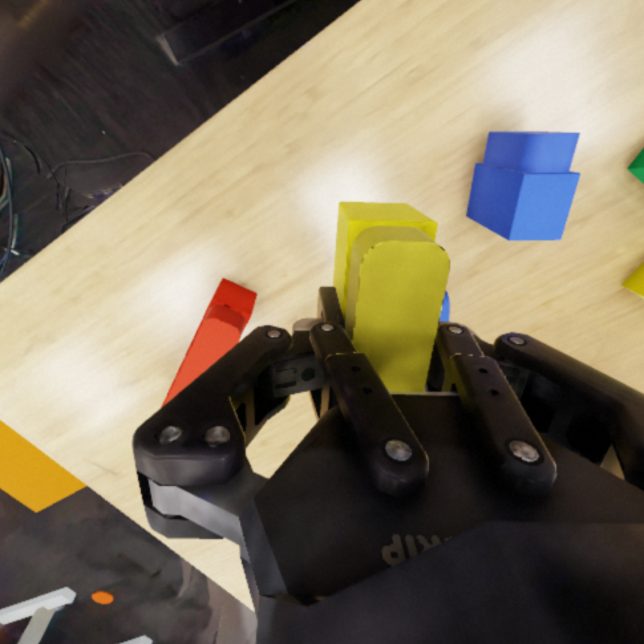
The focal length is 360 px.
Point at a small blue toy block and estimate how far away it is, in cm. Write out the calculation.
Location: (507, 202)
Edge pixels: (523, 131), (523, 240)
Size in the image = 240 - 131 = 109 px
Real size ~ 6.1 cm
Distance from the camera = focal length * real size / size in the image = 360 * 6.1 / 109 = 20.1 cm
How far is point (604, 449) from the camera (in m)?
0.10
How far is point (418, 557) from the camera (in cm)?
4.1
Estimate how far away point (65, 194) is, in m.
1.03
